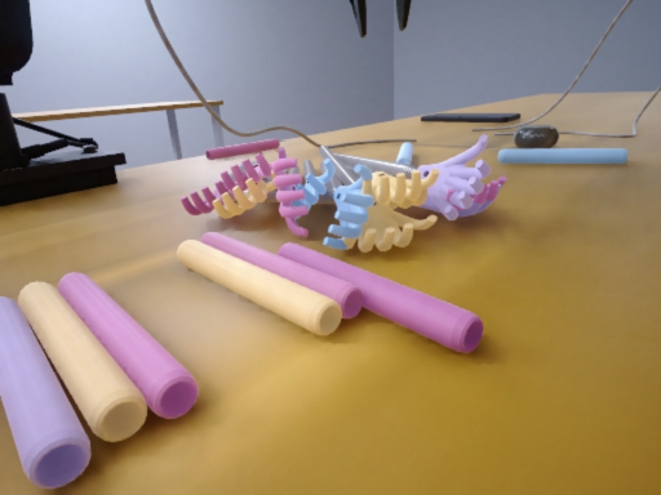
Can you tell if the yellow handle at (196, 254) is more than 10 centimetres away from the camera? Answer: yes
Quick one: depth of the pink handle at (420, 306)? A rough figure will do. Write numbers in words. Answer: fifteen centimetres
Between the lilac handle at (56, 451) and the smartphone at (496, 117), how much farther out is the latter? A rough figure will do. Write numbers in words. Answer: sixty-four centimetres
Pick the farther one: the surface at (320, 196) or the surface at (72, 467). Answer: the surface at (320, 196)
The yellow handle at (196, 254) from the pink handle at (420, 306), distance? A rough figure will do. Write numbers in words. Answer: eleven centimetres
